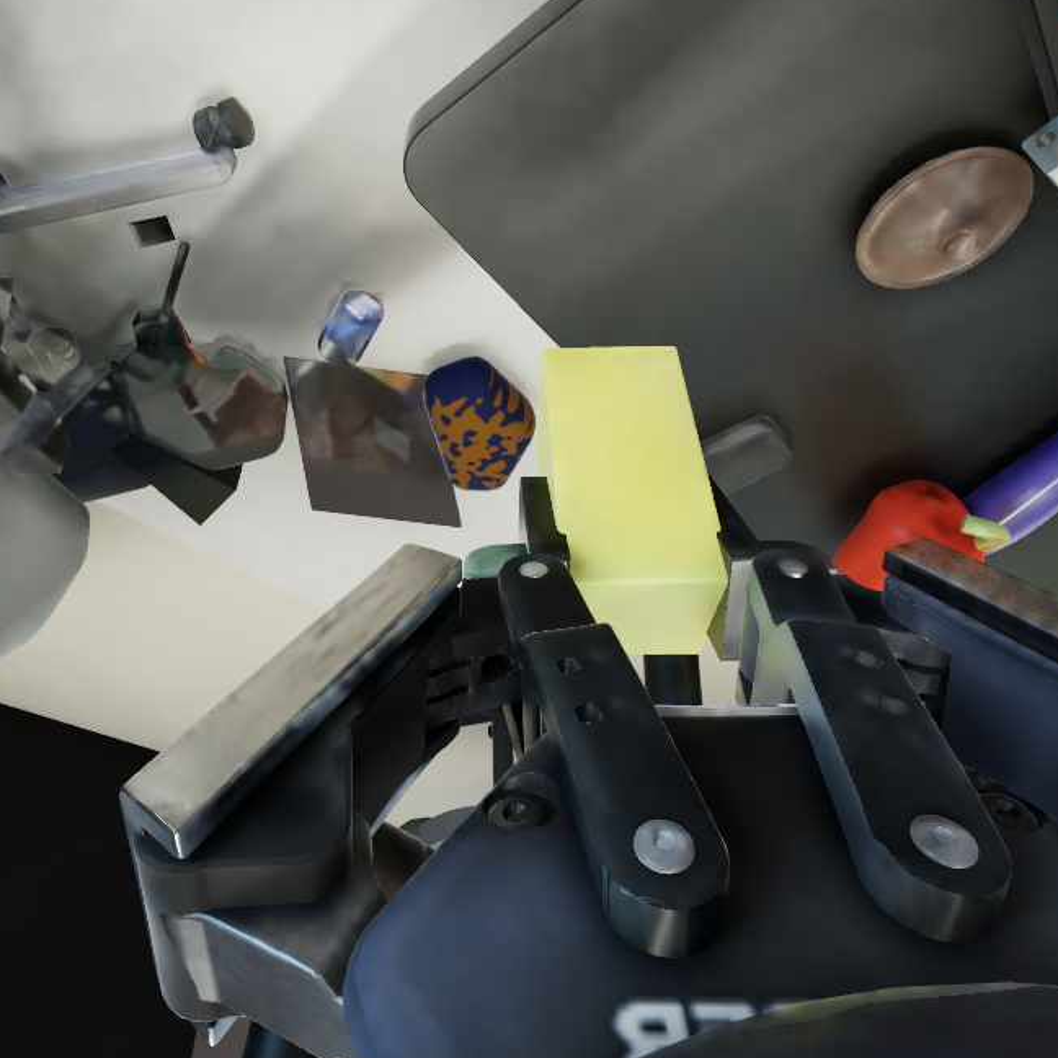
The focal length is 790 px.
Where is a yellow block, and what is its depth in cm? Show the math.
Position in the image: (611, 430)
Edges: (592, 348), (667, 654)
Span in the image = √((667 − 592)² + (654 − 348)²) = 315 px
True span ≈ 6.6 cm
Distance from the camera = focal length × true span ÷ span in the image = 790 × 6.6 ÷ 315 = 16.6 cm
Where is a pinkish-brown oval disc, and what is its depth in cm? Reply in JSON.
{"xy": [903, 234], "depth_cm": 23.7}
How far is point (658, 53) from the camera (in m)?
0.212
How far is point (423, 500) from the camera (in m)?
1.543
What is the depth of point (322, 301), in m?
1.184
